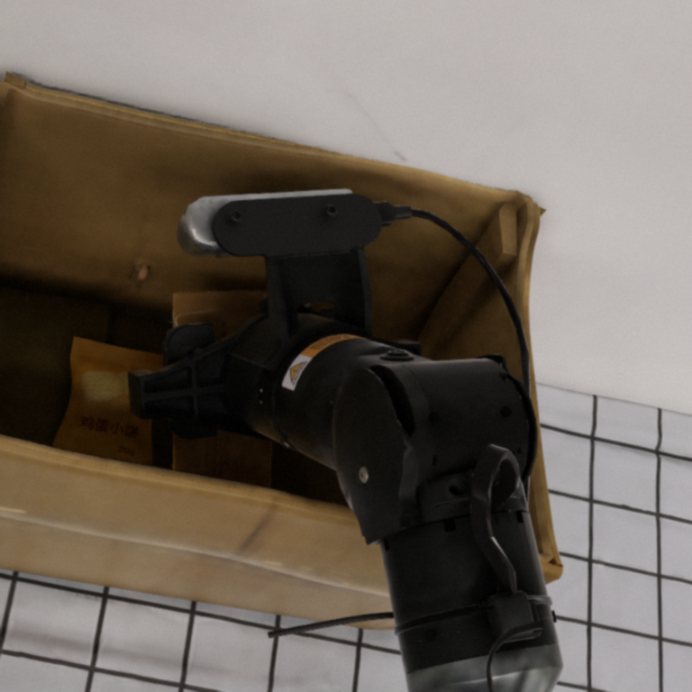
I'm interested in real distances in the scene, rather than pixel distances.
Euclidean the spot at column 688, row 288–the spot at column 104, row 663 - 37.2 centimeters
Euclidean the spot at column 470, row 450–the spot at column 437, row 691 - 8.6 centimeters
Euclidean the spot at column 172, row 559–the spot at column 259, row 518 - 9.2 centimeters
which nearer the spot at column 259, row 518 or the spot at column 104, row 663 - the spot at column 259, row 518
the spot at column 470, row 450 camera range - 49.7 centimeters
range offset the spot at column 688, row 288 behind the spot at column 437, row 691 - 28.1 centimeters
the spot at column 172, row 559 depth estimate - 66.1 centimeters
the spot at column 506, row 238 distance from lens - 67.9 centimeters
